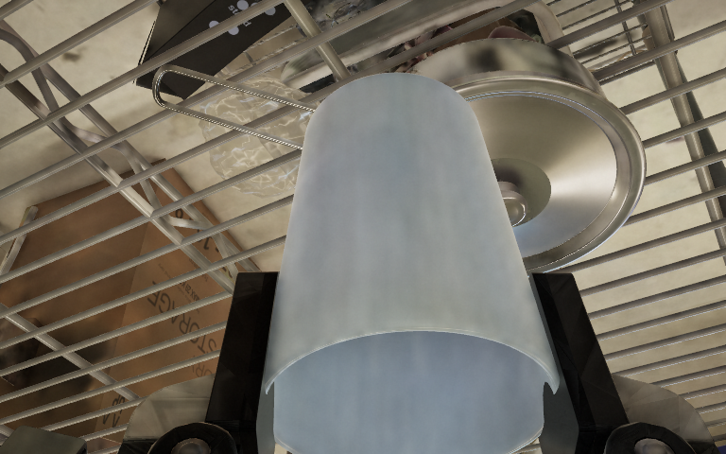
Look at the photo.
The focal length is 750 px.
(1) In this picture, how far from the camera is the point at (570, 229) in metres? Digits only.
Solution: 0.28
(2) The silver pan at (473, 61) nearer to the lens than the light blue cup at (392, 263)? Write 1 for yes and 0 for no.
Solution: 0
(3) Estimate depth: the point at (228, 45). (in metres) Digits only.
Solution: 0.81
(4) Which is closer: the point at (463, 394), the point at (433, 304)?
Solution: point at (433, 304)
